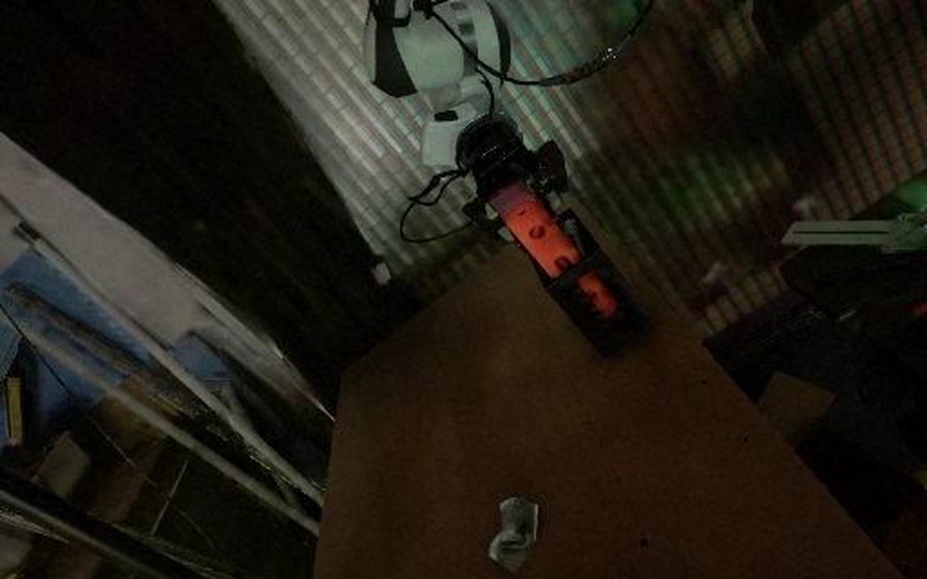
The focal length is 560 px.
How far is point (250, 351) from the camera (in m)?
1.696
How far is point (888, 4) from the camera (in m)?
1.161
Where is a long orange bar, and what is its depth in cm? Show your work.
Pixel: (551, 250)
Edge pixels: (519, 240), (550, 216)
Size in the image = √((550 − 519)² + (240 − 216)²) = 39 px
True size ≈ 4.1 cm
Distance from the camera = focal length × true size / size in the image = 560 × 4.1 / 39 = 58.9 cm
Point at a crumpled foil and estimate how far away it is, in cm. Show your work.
Pixel: (515, 547)
Edge pixels: (499, 530), (535, 539)
Size in the image = √((535 − 499)² + (539 − 530)²) = 37 px
True size ≈ 4.1 cm
Distance from the camera = focal length × true size / size in the image = 560 × 4.1 / 37 = 62.1 cm
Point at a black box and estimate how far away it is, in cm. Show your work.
Pixel: (634, 326)
Edge pixels: (559, 305), (613, 264)
Size in the image = √((613 − 559)² + (305 − 264)²) = 68 px
True size ≈ 7.7 cm
Distance from the camera = focal length × true size / size in the image = 560 × 7.7 / 68 = 63.4 cm
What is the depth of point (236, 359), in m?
1.618
